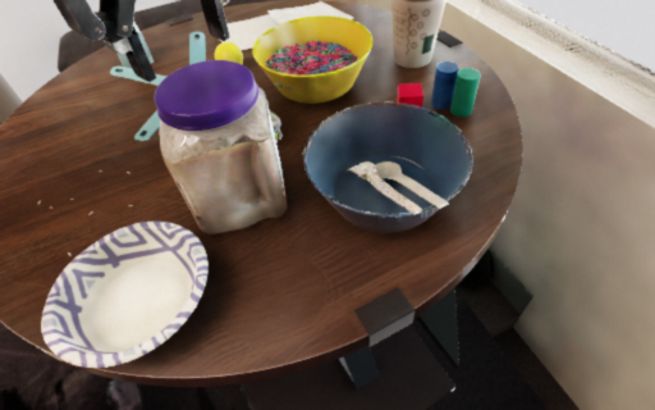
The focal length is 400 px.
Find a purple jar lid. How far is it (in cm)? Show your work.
Pixel: (228, 91)
Opposite edges: (157, 107), (255, 83)
Apparent span = sqrt((255 - 157)**2 + (107 - 83)**2) = 101 px
Actual span ~ 8.7 cm
Depth = focal length * actual span / apparent span = 400 * 8.7 / 101 = 34.5 cm
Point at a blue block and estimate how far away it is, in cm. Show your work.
Pixel: (445, 77)
Opposite edges: (439, 108), (449, 61)
Apparent span = sqrt((449 - 439)**2 + (108 - 61)**2) = 48 px
Actual span ~ 6.2 cm
Depth = focal length * actual span / apparent span = 400 * 6.2 / 48 = 51.7 cm
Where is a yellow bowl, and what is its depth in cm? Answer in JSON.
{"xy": [306, 32], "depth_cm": 64.5}
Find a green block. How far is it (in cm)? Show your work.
Pixel: (462, 104)
Opposite edges: (459, 116), (470, 67)
Apparent span = sqrt((470 - 459)**2 + (116 - 67)**2) = 50 px
Actual span ~ 6.3 cm
Depth = focal length * actual span / apparent span = 400 * 6.3 / 50 = 50.4 cm
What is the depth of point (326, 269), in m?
0.404
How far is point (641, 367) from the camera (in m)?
1.049
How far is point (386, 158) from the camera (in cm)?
49.9
